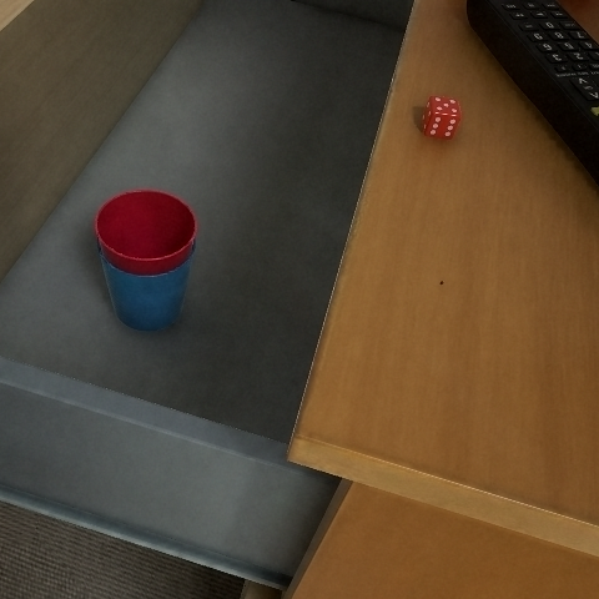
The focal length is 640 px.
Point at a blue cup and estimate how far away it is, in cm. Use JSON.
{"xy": [126, 290], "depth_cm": 47.6}
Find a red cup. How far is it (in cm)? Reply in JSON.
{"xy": [136, 237], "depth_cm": 52.0}
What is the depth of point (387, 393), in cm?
23.7
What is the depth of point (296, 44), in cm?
82.4
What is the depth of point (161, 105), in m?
0.715
